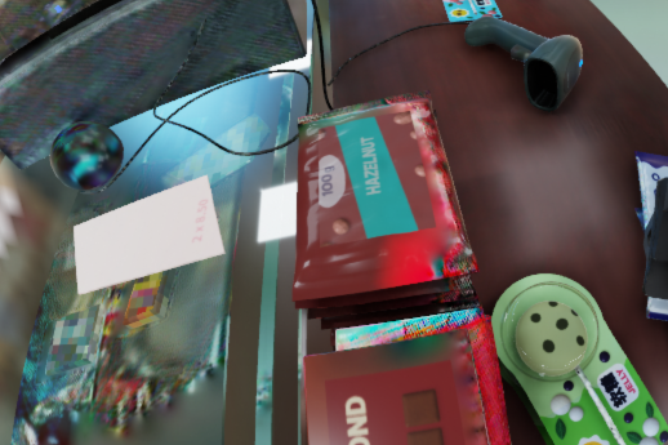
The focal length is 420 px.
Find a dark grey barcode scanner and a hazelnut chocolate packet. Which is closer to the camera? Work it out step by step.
Dark grey barcode scanner: at (543, 70), depth ≈ 38.0 cm
Hazelnut chocolate packet: at (393, 214), depth ≈ 20.7 cm
Compare the depths: 20.7 < 38.0
Closer to the camera: hazelnut chocolate packet
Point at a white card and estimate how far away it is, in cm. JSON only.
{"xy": [179, 226], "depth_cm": 27.2}
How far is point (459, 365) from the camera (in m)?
0.152
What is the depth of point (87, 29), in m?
0.300
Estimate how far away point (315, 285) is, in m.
0.203
